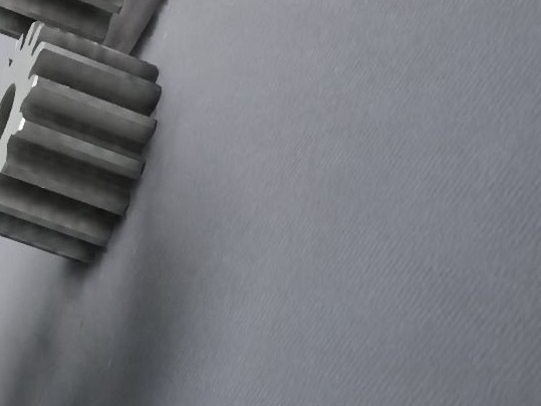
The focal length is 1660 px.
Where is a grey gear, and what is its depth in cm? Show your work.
Location: (49, 148)
Edge pixels: (27, 245), (98, 44)
Apparent size = √((98 − 27)² + (245 − 44)²) = 213 px
True size ≈ 4.1 cm
Depth = focal length × true size / apparent size = 1660 × 4.1 / 213 = 32.0 cm
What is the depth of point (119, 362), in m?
0.285
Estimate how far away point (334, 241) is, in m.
0.217
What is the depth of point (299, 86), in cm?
25.0
